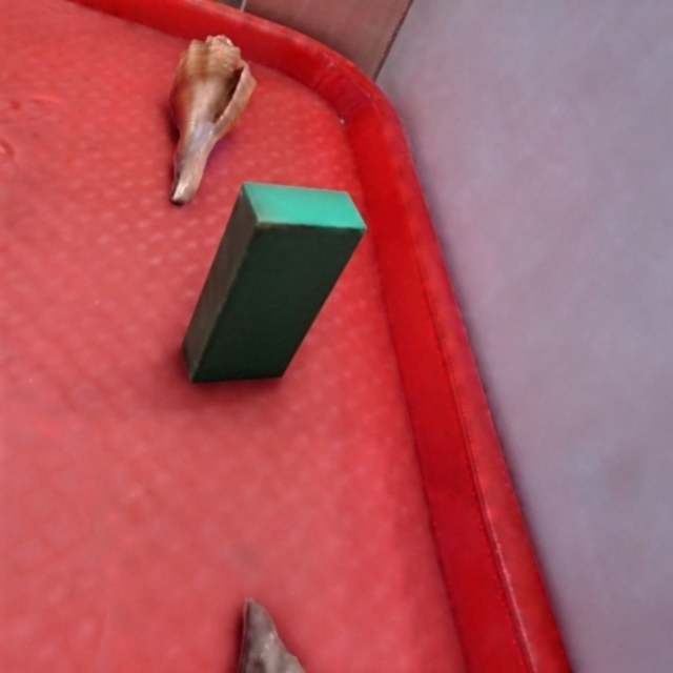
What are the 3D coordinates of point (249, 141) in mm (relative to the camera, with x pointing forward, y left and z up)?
(277, 36, 81)

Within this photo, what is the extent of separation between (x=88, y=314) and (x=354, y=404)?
8.2 cm

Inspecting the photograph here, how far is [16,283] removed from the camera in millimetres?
186

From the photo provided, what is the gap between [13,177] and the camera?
0.21 meters

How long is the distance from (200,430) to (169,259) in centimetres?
6.4

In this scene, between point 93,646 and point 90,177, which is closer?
point 93,646

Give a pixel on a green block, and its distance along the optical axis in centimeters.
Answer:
(260, 281), 16.2 centimeters

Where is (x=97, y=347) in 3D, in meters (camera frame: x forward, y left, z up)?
(0.183, 0.065, -0.003)

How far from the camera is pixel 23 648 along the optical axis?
0.13 m

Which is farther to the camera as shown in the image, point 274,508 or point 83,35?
point 83,35

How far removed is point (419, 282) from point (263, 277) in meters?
0.09

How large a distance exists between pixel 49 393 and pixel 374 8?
26.1 centimetres

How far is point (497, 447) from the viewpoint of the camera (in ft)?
0.65

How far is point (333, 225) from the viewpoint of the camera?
15.5cm

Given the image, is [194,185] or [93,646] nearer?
[93,646]

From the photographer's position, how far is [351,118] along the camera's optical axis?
317 mm

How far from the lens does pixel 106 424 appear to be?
169 millimetres

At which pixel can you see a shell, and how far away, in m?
[227,81], 0.257 m

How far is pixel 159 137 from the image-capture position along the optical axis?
255mm
